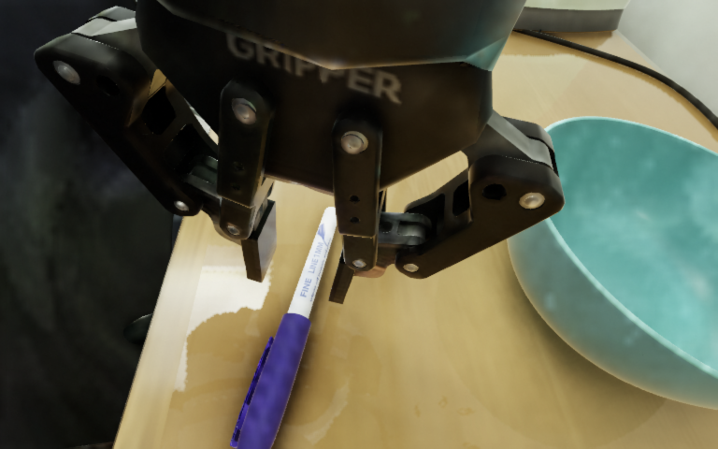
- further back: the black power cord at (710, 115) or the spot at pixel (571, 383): black power cord at (710, 115)
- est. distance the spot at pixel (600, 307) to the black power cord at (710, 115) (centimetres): 43.3
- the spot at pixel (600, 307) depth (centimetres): 13.7
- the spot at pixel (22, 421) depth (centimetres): 15.0
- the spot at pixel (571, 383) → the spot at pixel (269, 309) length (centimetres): 16.6
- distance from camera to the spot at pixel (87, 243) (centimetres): 32.3
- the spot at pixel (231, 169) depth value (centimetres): 9.3
